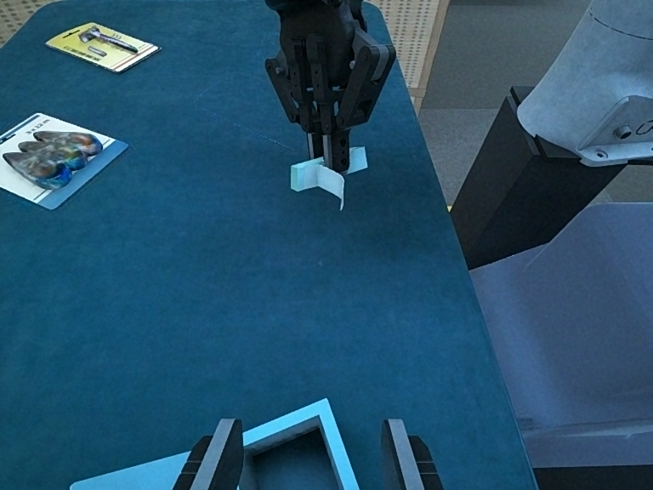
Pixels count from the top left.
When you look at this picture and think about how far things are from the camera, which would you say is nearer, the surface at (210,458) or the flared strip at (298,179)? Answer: The surface at (210,458)
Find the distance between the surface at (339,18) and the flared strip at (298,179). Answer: 114 mm
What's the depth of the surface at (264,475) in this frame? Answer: 251 mm
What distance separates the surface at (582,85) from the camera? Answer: 417 mm
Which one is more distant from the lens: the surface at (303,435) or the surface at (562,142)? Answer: The surface at (562,142)
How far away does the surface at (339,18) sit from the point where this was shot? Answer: 221 mm
